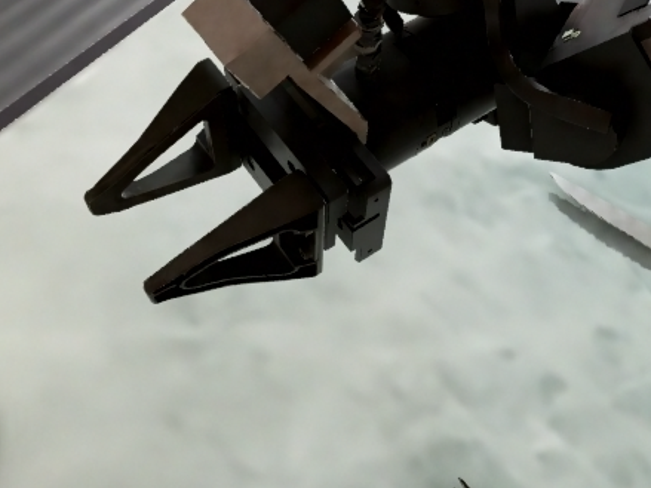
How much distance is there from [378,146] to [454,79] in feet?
0.156

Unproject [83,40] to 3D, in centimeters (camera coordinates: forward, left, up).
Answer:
(94.9, 26.7, 22.6)

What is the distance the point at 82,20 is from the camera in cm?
96.6

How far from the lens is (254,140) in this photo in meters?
0.391

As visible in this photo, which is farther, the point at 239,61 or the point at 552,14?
the point at 552,14

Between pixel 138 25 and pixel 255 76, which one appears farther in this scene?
pixel 138 25

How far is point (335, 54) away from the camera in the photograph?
0.297 metres

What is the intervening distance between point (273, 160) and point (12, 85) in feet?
1.968

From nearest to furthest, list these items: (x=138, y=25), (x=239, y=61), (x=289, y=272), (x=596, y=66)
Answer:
1. (x=239, y=61)
2. (x=596, y=66)
3. (x=289, y=272)
4. (x=138, y=25)

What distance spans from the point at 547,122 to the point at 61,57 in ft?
2.349

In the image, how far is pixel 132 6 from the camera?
99.7cm

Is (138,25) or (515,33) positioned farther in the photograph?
(138,25)

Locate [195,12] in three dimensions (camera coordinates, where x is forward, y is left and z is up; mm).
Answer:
(282, 43, 77)

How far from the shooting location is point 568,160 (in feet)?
1.137

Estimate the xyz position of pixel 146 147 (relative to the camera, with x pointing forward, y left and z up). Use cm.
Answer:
(35.2, 7.3, 4.0)

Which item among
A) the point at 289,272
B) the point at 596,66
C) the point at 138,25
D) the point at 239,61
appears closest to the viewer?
the point at 239,61

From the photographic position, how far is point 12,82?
2.932 ft

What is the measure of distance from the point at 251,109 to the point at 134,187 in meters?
0.064

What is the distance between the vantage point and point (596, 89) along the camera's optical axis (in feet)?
1.077

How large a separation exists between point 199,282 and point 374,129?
0.318 ft

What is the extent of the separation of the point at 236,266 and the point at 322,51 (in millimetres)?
107

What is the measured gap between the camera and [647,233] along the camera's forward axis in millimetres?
529

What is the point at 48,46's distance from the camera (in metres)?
0.932
